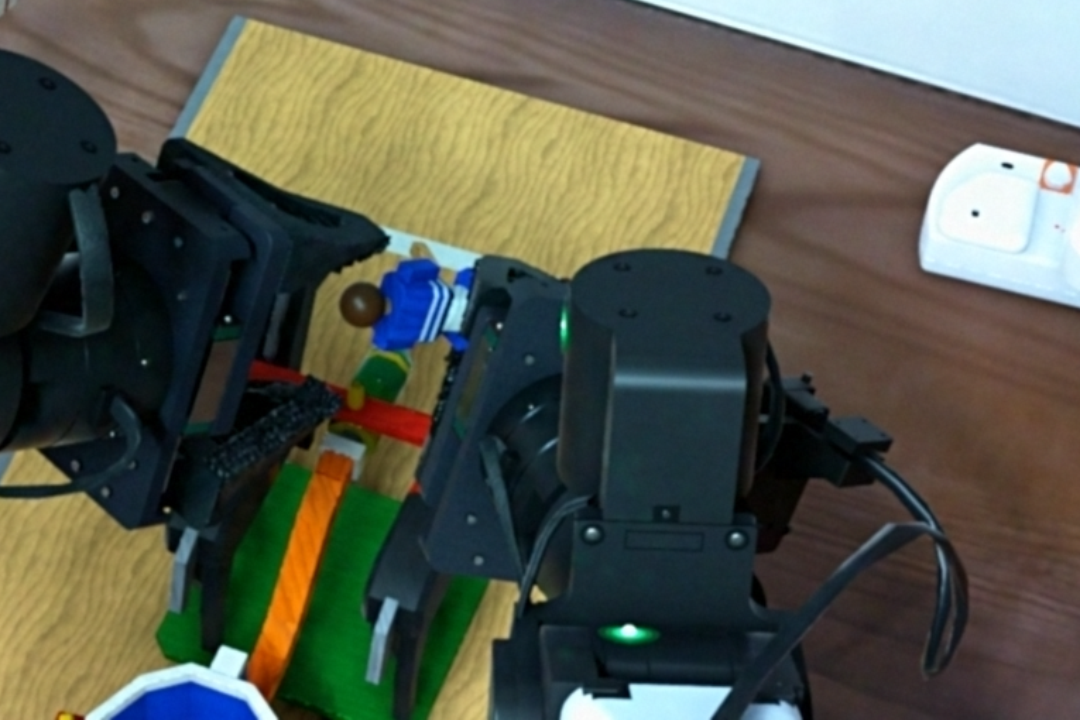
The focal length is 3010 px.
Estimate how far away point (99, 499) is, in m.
0.937
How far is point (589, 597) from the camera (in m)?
0.841
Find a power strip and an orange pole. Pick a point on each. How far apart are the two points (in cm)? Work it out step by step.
Power strip: pixel (988, 198), depth ≈ 131.5 cm
Orange pole: pixel (335, 458), depth ≈ 112.7 cm
Offset in the image plane ≈ 30.0 cm
Depth offset = 131.5 - 112.7 = 18.8 cm
Straight-line distance = √(offset in the image plane² + depth offset²) = √(30.0² + 18.8²) = 35.4 cm
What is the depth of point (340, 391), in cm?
113.1
